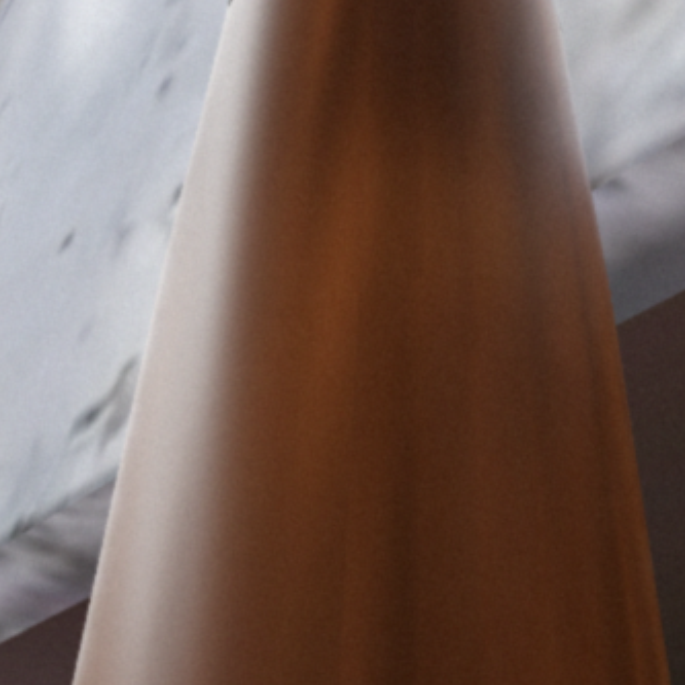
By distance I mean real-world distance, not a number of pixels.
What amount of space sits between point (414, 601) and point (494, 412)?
0.047ft

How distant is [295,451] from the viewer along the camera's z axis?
81mm

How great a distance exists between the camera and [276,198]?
9.7 cm

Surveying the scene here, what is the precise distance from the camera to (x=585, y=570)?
7.9 cm

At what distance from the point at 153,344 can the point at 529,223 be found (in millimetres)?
26

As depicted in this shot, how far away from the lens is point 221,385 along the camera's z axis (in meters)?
0.087

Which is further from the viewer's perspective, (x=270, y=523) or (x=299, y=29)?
(x=299, y=29)

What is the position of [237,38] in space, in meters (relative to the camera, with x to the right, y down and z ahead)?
(-0.009, -0.025, 0.120)

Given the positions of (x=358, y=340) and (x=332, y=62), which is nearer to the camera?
(x=358, y=340)

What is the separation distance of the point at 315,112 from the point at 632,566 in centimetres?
3.9

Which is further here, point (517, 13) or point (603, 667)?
point (517, 13)

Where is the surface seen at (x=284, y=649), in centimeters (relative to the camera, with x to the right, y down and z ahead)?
(-0.3, 1.5, 7.2)

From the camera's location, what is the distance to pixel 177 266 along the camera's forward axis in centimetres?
10.2

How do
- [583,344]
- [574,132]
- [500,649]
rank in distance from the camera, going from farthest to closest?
[574,132]
[583,344]
[500,649]

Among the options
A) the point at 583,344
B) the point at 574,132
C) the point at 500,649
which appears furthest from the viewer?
the point at 574,132

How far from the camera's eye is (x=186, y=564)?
79 millimetres

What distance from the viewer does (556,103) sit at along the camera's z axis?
4.46 inches

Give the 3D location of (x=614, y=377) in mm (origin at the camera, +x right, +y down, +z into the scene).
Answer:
(18, 2, 96)

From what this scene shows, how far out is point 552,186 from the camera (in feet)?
0.339

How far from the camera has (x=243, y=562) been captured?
7.7 cm

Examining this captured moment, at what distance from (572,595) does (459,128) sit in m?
0.037

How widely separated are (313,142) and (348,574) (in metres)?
0.036
